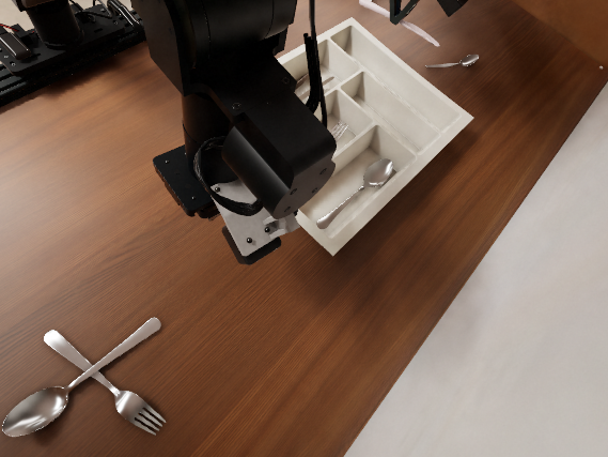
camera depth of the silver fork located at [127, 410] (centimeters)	38.5
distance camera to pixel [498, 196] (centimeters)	68.2
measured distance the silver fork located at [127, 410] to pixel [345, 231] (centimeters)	36.8
